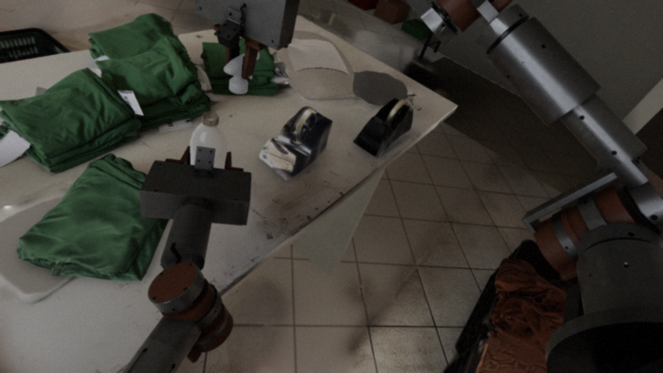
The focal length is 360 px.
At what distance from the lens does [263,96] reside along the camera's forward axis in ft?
3.346

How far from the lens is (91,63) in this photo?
32.36 inches

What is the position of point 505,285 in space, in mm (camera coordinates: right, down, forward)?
(650, 370, 1352)

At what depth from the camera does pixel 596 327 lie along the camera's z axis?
313 millimetres

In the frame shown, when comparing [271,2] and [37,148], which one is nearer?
[271,2]

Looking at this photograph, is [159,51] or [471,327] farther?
[471,327]

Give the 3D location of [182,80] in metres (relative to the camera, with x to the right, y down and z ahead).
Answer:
(-0.321, -0.229, 0.785)

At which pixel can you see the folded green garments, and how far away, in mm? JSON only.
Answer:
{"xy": [157, 78], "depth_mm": 781}

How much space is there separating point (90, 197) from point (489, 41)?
63.2cm

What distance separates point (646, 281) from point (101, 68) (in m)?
0.970

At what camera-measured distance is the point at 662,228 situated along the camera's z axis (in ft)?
1.373

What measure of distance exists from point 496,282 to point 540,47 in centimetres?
115.2

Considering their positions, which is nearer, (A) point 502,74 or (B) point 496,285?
(A) point 502,74

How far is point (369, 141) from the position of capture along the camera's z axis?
3.094 feet

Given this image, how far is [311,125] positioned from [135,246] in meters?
0.466

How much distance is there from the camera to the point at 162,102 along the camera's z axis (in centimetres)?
79.4

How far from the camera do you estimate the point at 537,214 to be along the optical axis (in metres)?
0.522

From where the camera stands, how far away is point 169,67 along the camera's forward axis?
2.637ft
